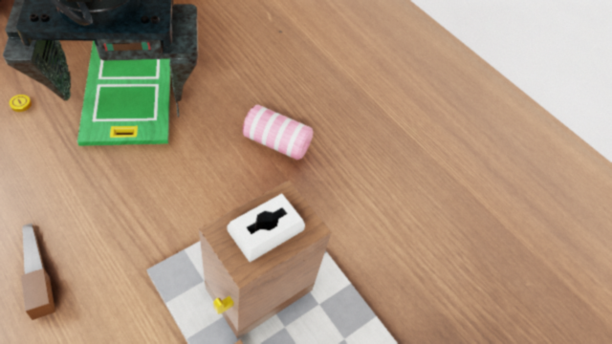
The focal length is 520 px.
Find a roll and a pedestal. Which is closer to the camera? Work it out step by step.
Roll: at (287, 136), depth ≈ 43.7 cm
Pedestal: at (268, 262), depth ≈ 29.0 cm
Comparison: 29.0 < 43.7
Closer to the camera: pedestal
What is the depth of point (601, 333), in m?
0.397
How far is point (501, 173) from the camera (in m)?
0.476
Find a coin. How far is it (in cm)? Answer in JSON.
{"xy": [25, 102], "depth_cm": 45.3}
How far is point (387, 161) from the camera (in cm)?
46.9
